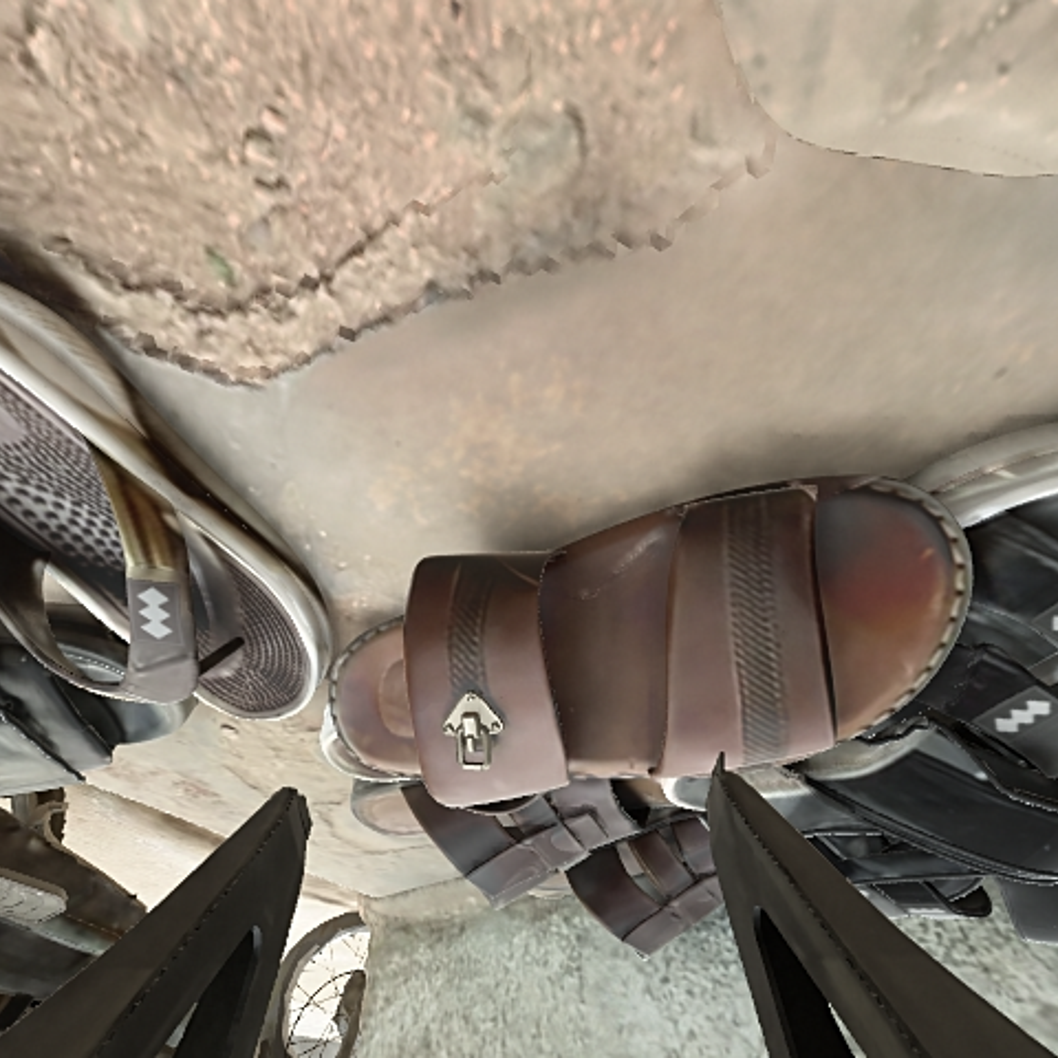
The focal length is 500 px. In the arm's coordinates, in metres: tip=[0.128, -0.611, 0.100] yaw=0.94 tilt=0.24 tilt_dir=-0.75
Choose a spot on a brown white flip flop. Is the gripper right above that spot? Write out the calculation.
Brown white flip flop: at (67, 452)
Going straight down, the gripper lands at: (523, 418)
Error right in the picture ≈ -0.185 m
Error up in the picture ≈ -0.003 m
Picture right, in the arm's axes = (cos(yaw), sin(yaw)) = (cos(0.94), sin(0.94)) = (0.590, 0.808)
Picture up, in the arm's axes = (-sin(yaw), cos(yaw)) = (-0.808, 0.590)
Move = error right · picture right + error up · picture up = -0.185 · (0.590, 0.808) + (-0.003) · (-0.808, 0.590) = (-0.107, -0.151) m
New position = tip + move = (0.128, -0.611) + (-0.107, -0.151) = (0.021, -0.762) m
Length of the move = √((-0.107)² + (-0.151)²) = 0.185 m
Lined up (within 0.02 m)? 0.185 ≥ 0.02, so no
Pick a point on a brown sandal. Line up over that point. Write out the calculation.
Brown sandal: at (574, 653)
Going straight down, the gripper lands at: (523, 418)
Error right in the picture ≈ 0.024 m
Error up in the picture ≈ -0.099 m
Picture right, in the arm's axes = (cos(yaw), sin(yaw)) = (cos(0.94), sin(0.94)) = (0.590, 0.808)
Picture up, in the arm's axes = (-sin(yaw), cos(yaw)) = (-0.808, 0.590)
Move = error right · picture right + error up · picture up = 0.024 · (0.590, 0.808) + (-0.099) · (-0.808, 0.590) = (0.094, -0.039) m
New position = tip + move = (0.128, -0.611) + (0.094, -0.039) = (0.222, -0.650) m
Length of the move = √(0.094² + (-0.039)²) = 0.102 m
Lined up to begin with (within 0.02 m)? 0.102 ≥ 0.02, so no
